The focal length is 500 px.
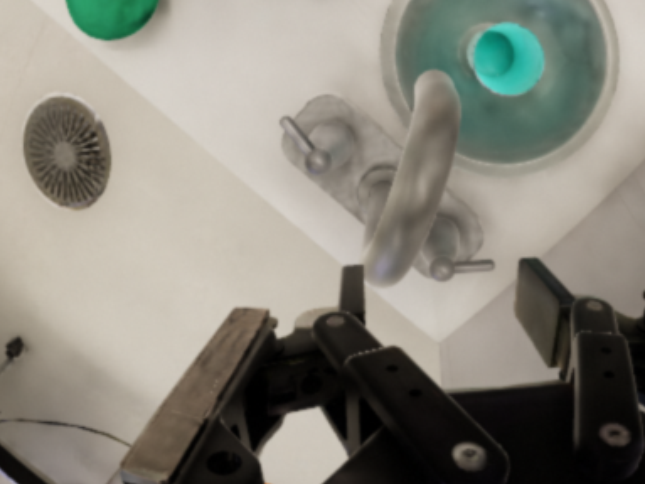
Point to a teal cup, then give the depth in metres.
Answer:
(504,44), 0.344 metres

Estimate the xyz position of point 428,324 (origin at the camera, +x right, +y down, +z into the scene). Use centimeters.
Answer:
(8.5, 6.6, 39.0)

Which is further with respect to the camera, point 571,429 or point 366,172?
point 366,172

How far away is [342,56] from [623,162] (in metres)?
0.214

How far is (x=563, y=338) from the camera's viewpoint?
0.126 meters

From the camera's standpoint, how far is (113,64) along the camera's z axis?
0.339 m

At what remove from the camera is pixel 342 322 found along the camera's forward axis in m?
0.121

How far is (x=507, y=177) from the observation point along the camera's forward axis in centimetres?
32.8

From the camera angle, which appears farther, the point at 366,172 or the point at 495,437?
the point at 366,172

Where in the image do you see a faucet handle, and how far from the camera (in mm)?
[437,248], 308 mm

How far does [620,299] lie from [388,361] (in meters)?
0.216

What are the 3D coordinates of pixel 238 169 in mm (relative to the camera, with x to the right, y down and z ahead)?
(-62, -53, 360)

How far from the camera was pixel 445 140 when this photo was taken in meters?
0.177

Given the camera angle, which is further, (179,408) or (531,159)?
(531,159)

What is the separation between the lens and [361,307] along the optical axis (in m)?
0.133

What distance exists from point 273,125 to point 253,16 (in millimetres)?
78

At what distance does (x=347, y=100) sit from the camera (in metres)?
0.318

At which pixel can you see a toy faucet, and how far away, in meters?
[421, 177], 0.175 meters

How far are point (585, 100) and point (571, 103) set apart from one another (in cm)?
1.4

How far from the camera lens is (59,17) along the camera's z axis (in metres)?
0.328
